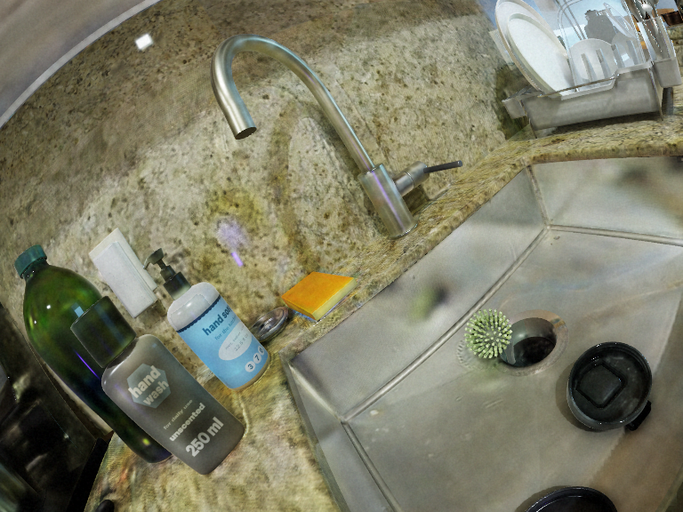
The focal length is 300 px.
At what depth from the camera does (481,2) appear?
532 mm

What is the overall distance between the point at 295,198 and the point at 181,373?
0.315 metres

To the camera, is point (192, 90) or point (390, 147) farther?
point (390, 147)

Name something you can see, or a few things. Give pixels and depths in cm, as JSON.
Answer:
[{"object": "orange sponge", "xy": [311, 295], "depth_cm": 40.1}, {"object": "grey bottle", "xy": [147, 366], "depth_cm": 19.0}, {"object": "water faucet spout", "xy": [232, 100], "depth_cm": 24.0}, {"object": "grey dish rack", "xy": [550, 112], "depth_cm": 42.7}, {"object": "black disc", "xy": [600, 375], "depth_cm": 21.3}, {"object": "soap pump bottle", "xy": [216, 349], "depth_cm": 28.6}]

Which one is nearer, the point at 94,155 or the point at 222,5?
the point at 94,155

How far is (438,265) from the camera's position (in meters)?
0.410

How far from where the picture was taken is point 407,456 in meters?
0.290

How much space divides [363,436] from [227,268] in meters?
0.314

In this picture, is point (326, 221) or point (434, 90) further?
point (434, 90)

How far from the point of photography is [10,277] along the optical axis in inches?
11.58

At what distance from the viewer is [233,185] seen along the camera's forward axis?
16.65 inches

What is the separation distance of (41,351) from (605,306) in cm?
66.5

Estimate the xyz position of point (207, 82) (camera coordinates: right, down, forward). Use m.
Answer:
(-0.210, -0.272, 0.383)

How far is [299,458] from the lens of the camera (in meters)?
0.183

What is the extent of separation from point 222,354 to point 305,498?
0.595 feet

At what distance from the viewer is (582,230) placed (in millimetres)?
418

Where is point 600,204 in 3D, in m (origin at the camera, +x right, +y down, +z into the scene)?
(0.423, -0.085, 0.356)

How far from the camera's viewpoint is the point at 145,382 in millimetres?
186
